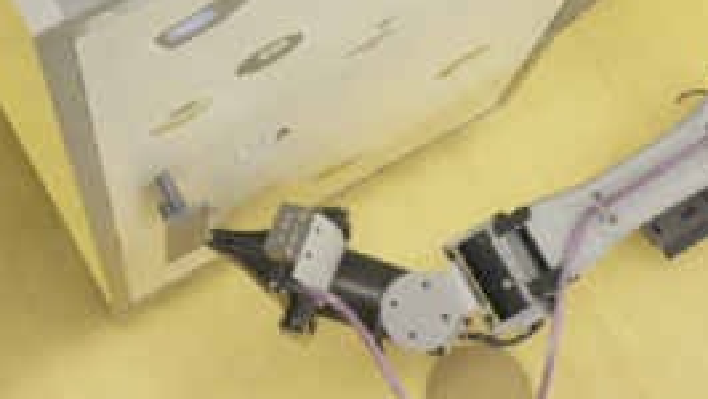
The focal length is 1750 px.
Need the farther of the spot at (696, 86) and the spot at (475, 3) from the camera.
The spot at (696, 86)
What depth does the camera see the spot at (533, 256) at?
Roughly 1.32m
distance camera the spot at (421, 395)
Roughly 1.64m
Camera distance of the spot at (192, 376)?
Roughly 1.62m
